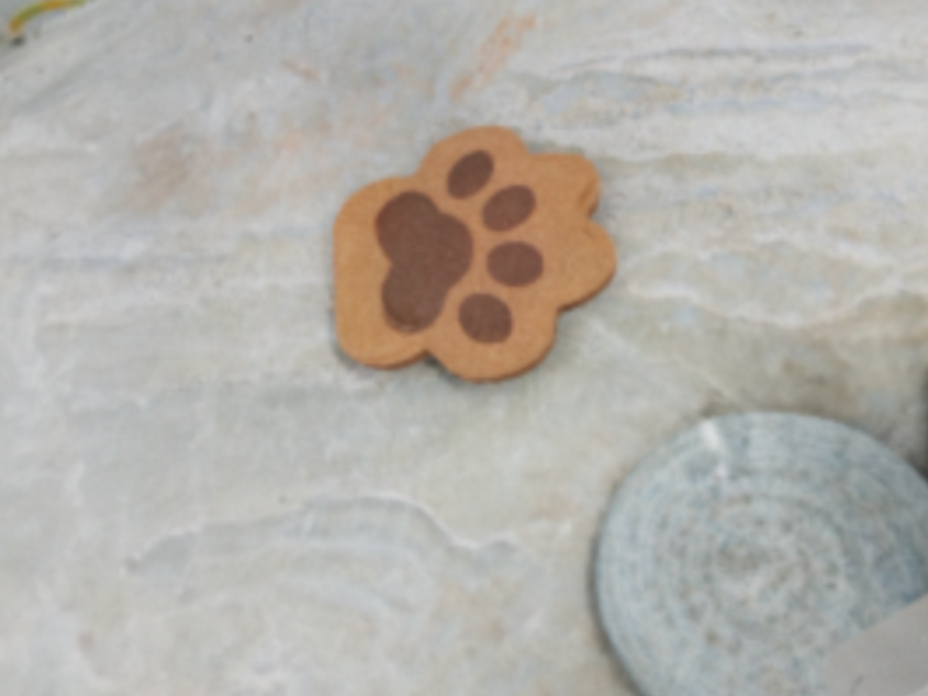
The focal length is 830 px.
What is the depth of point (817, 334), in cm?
29.5
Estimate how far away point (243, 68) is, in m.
0.454
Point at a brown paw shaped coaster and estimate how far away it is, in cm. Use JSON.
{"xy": [513, 211], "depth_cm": 35.0}
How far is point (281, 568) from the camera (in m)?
0.321
